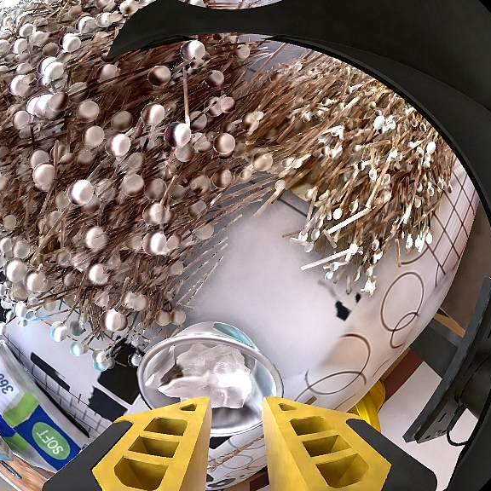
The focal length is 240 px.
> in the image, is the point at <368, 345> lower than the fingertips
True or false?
False.
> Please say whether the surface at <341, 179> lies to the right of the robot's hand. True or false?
true
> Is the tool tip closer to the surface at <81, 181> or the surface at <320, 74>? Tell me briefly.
the surface at <81, 181>
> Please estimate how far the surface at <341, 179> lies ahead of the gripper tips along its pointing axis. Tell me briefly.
About 0.058 meters.
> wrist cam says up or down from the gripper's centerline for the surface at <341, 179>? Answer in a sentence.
Shift up, then it points at the surface at <341, 179>.
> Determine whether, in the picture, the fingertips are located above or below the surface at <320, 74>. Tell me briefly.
In the picture, the fingertips are below the surface at <320, 74>.
